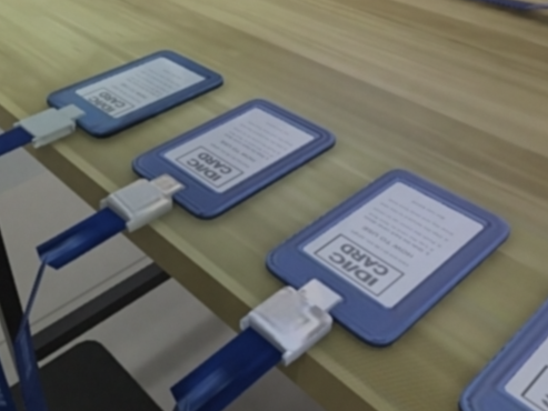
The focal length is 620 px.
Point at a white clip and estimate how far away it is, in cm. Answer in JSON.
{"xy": [40, 123], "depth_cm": 38.4}
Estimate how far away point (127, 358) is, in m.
1.13
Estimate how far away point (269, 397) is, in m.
1.06
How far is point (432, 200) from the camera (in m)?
0.32
